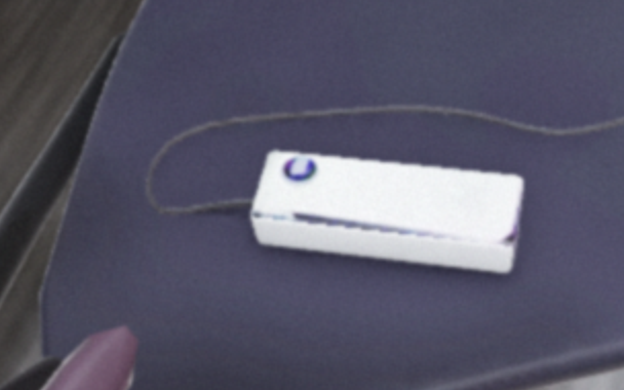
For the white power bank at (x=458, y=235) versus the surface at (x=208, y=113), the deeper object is the surface at (x=208, y=113).
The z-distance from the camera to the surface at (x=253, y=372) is 54.9 cm.
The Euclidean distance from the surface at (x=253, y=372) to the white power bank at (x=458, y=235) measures 14.0 cm.
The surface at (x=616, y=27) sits 68.9 cm from the camera.
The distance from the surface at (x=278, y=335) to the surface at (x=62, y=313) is 13.2 cm.
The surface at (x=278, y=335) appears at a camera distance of 56.2 cm.
